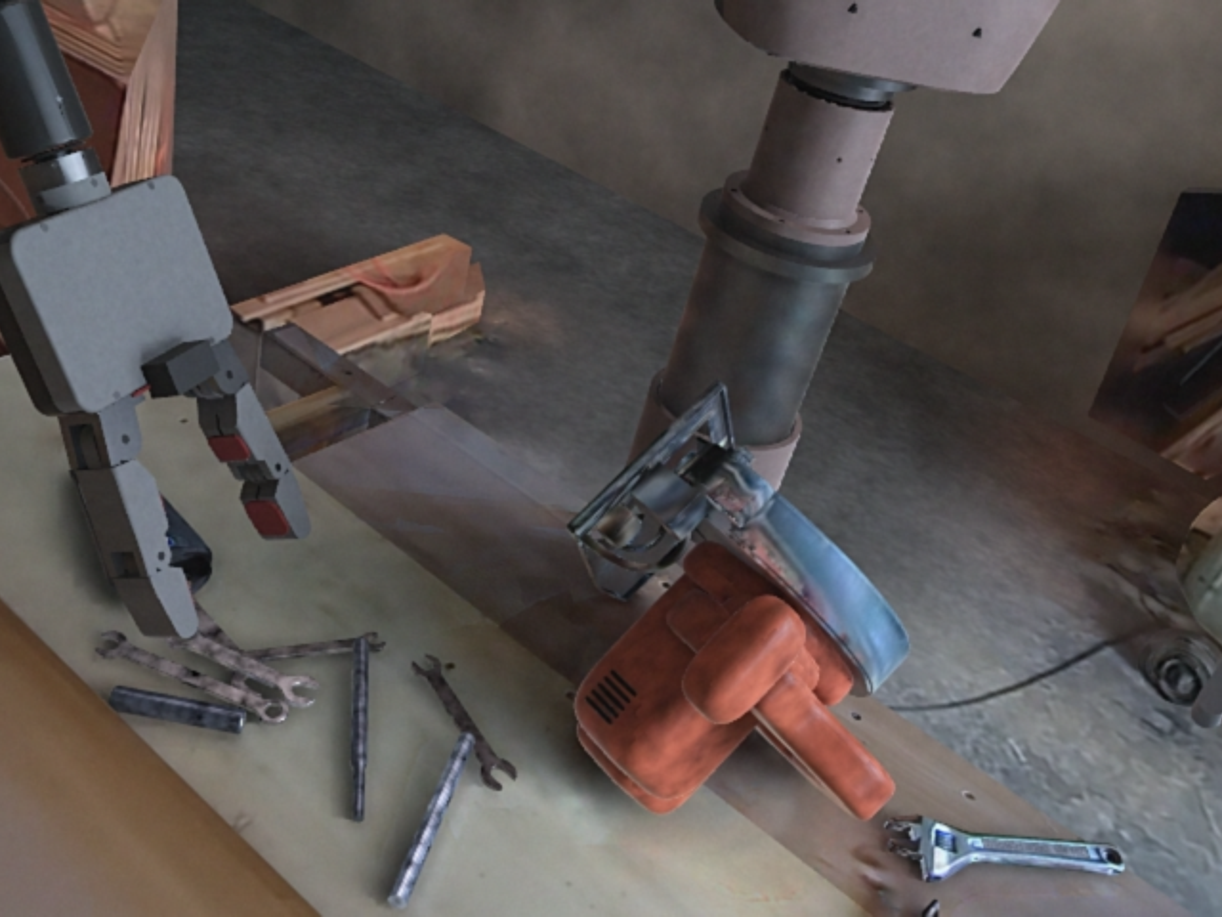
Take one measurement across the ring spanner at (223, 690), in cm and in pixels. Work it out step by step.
Actual span ≈ 13.5 cm
Endpoints: (116, 647), (286, 716)
Span in the image = √((286 − 116)² + (716 − 647)²) = 183 px
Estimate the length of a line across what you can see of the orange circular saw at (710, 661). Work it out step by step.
Actual span ≈ 22.1 cm
Endpoints: (588, 754), (848, 557)
Span in the image = √((848 − 588)² + (754 − 557)²) = 326 px
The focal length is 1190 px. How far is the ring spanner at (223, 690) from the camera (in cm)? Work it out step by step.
Depth = focal length × actual span ÷ span in the image = 1190 × 13.5 ÷ 183 = 87.8 cm
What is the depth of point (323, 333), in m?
2.44
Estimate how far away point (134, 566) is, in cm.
74.9
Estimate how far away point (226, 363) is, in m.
0.80
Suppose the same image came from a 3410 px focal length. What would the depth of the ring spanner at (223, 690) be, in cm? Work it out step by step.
Depth = focal length × actual span ÷ span in the image = 3410 × 13.5 ÷ 183 = 251.6 cm
